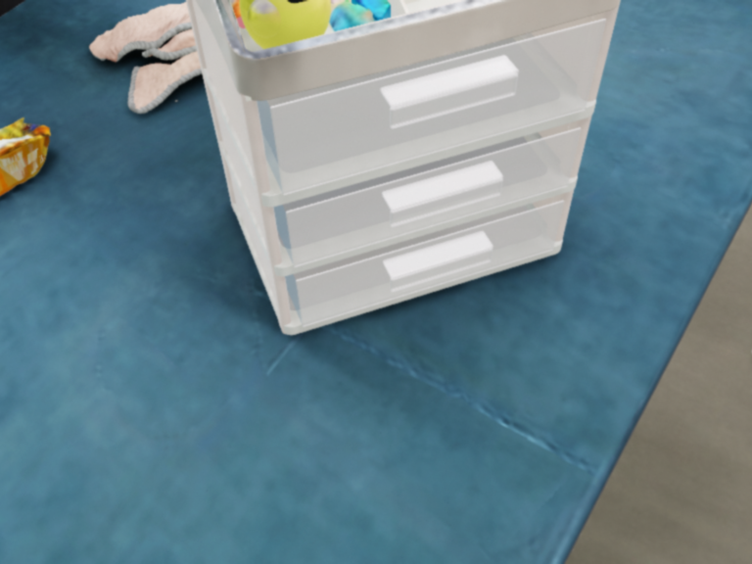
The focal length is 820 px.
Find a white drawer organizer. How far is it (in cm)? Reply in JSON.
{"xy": [459, 149], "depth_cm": 46.9}
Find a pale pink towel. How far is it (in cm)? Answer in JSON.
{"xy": [140, 28], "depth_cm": 75.1}
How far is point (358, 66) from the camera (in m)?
0.40
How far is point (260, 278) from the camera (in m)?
0.59
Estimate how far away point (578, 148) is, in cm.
51.0
